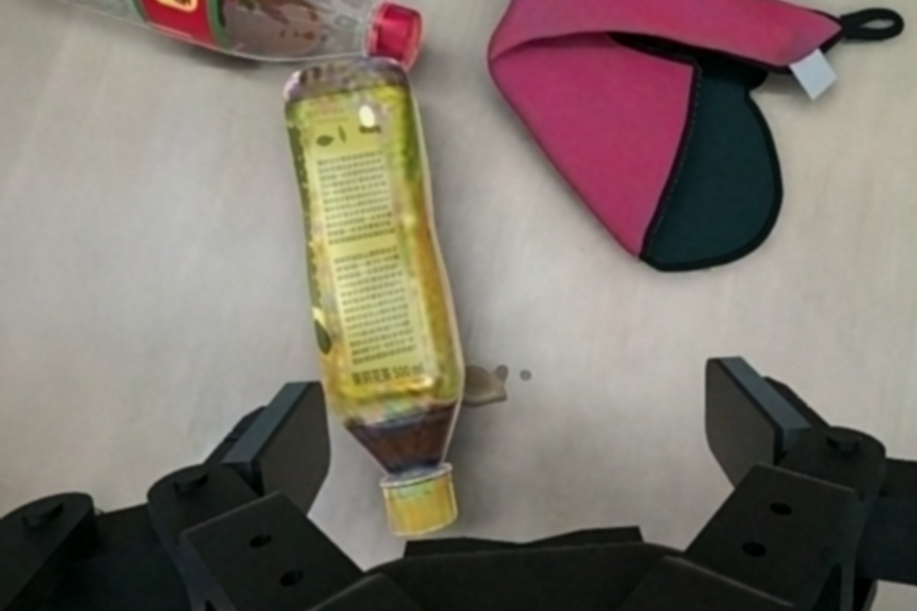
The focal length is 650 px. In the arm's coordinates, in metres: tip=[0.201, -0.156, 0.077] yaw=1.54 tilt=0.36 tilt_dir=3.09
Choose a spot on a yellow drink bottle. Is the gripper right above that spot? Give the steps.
Yellow drink bottle: pixel (366, 266)
Where the gripper would land: (513, 375)
Offset right in the picture ≈ -0.060 m
Offset up in the picture ≈ 0.050 m
Picture right, in the arm's axes = (cos(yaw), sin(yaw)) = (cos(1.54), sin(1.54)) = (0.031, 1.000)
Picture up, in the arm's axes = (-sin(yaw), cos(yaw)) = (-1.000, 0.031)
Move = offset right * picture right + offset up * picture up = -0.060 * (0.031, 1.000) + 0.050 * (-1.000, 0.031) = (-0.052, -0.058) m
Target = tip + move = (0.201, -0.156) + (-0.052, -0.058) = (0.149, -0.214) m
Length of the move = sqrt((-0.052)^2 + (-0.058)^2) = 0.078 m
Lined up (within 0.02 m)? 0.078 >= 0.02, so no
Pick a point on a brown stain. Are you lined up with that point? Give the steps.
Brown stain: pixel (493, 393)
Where the gripper would land: (513, 375)
Offset right in the picture ≈ -0.010 m
Offset up in the picture ≈ -0.008 m
Picture right, in the arm's axes = (cos(yaw), sin(yaw)) = (cos(1.54), sin(1.54)) = (0.031, 1.000)
Picture up, in the arm's axes = (-sin(yaw), cos(yaw)) = (-1.000, 0.031)
Move = offset right * picture right + offset up * picture up = -0.010 * (0.031, 1.000) + (-0.008) * (-1.000, 0.031) = (0.008, -0.010) m
Target = tip + move = (0.201, -0.156) + (0.008, -0.010) = (0.209, -0.166) m
Length of the move = sqrt(0.008^2 + (-0.010)^2) = 0.013 m
Lined up (within 0.02 m)? 0.013 < 0.02, so yes
